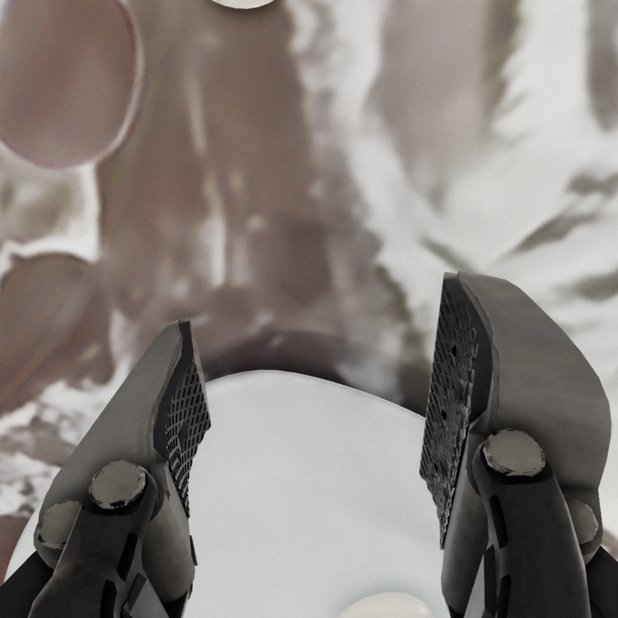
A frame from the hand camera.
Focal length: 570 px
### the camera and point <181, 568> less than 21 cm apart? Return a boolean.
true

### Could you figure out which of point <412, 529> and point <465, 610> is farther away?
point <412, 529>

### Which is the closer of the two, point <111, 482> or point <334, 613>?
point <111, 482>

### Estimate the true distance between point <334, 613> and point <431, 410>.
approx. 13.7 cm

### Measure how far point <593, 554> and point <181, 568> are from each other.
approx. 6.5 cm

